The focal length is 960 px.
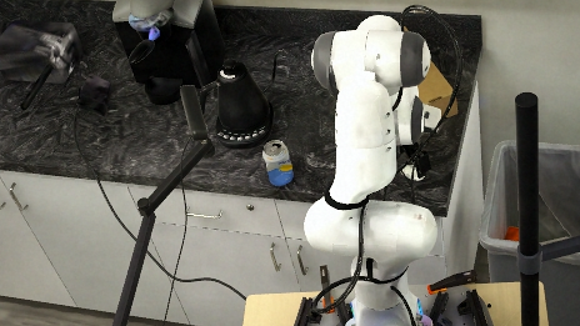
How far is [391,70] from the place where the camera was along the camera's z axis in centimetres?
172.3

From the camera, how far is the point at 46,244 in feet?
10.04

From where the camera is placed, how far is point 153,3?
8.572 ft

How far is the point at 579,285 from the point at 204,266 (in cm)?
108.7

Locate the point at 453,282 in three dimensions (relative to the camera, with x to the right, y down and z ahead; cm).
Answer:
(36.5, 26.9, 214.7)

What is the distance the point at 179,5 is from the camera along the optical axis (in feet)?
8.66

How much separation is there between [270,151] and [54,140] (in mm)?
724

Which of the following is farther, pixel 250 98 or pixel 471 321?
pixel 250 98

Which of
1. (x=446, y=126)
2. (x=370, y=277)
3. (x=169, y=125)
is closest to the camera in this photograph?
(x=370, y=277)

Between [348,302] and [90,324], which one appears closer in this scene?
[348,302]

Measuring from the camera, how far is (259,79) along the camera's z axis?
2799 mm

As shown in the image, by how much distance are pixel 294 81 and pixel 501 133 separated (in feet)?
2.30

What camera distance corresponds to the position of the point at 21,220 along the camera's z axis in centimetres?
299.2

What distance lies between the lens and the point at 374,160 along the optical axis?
1720 mm

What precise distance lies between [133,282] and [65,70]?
1139 mm

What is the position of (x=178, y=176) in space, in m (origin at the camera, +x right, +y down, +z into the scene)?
(-0.251, 0.031, 2.149)

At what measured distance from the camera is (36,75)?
2940mm
